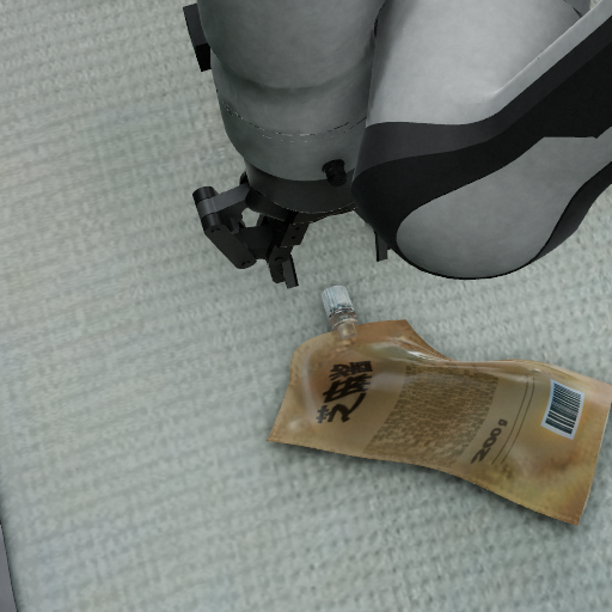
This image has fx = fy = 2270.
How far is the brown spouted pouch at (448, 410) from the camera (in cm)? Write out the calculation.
Actual size ≈ 18.5 cm
Endpoints: (290, 367), (599, 452)
Apparent size = sqrt((599 - 290)^2 + (452 - 367)^2) = 320 px
Depth = focal length * actual size / apparent size = 2270 * 18.5 / 320 = 131.2 cm
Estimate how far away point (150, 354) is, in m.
1.34
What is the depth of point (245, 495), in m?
1.30
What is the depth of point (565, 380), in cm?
129.6
